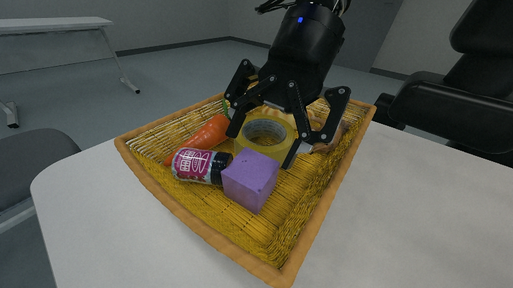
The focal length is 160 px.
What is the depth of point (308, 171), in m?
0.289
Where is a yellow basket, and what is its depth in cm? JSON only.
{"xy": [244, 231], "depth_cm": 21.3}
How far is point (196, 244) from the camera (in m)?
0.202
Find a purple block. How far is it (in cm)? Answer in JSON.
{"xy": [240, 178], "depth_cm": 20.1}
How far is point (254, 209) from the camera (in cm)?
21.7
